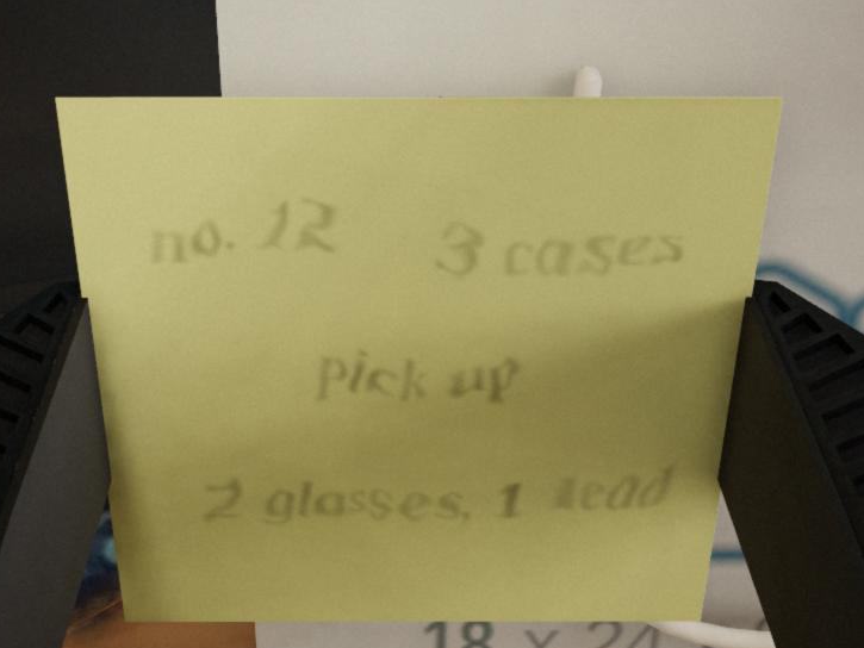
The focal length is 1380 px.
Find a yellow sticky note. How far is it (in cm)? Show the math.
Pixel: (316, 450)
Endpoints: (95, 359), (736, 359)
Size in pixels = 736 - 95 = 641 px
Actual size ≈ 7.5 cm
Depth = focal length · actual size / size in pixels = 1380 · 7.5 / 641 = 16.1 cm
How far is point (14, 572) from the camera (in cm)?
12.8
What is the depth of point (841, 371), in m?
0.145
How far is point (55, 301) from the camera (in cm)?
15.7
